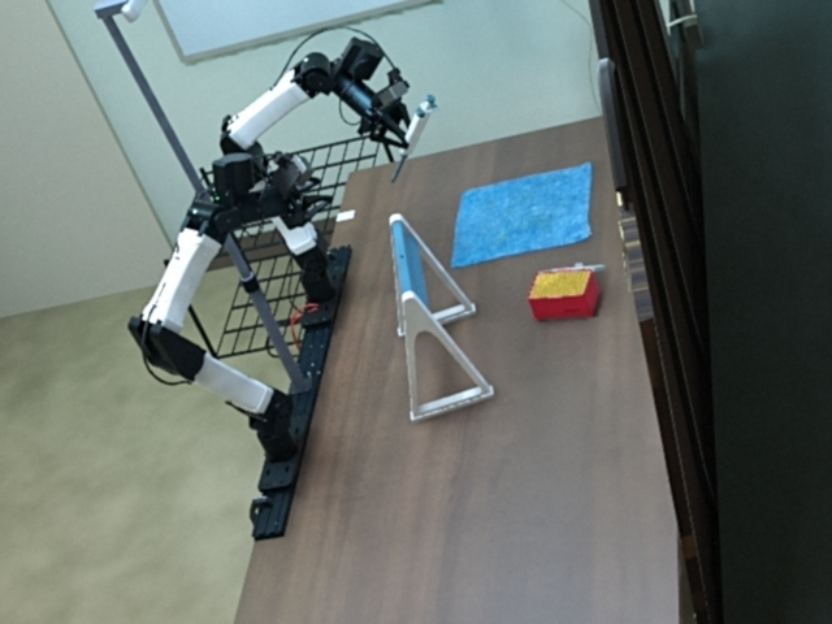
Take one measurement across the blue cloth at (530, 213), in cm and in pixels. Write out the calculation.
Physical size ≈ 30.9 cm
Opposite edges: (455, 230), (590, 201)
Size in pixels = √((590 − 455)² + (230 − 201)²) = 138 px
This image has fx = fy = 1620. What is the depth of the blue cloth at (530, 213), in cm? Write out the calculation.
Distance from the camera = focal length × physical size ÷ size in pixels = 1620 × 30.9 ÷ 138 = 362.7 cm
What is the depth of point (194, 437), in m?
4.62
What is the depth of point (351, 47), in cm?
317.7
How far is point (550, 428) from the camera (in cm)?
300.5
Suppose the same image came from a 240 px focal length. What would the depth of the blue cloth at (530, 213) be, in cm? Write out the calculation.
Distance from the camera = focal length × physical size ÷ size in pixels = 240 × 30.9 ÷ 138 = 53.7 cm
